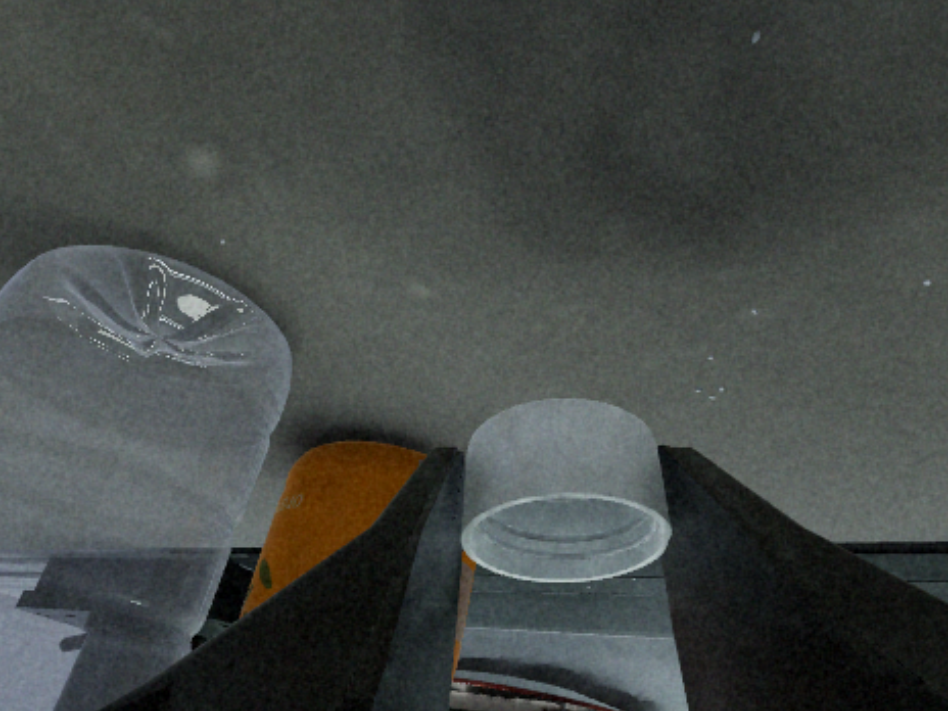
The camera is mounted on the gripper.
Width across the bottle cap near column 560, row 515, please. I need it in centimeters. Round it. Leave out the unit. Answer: 3
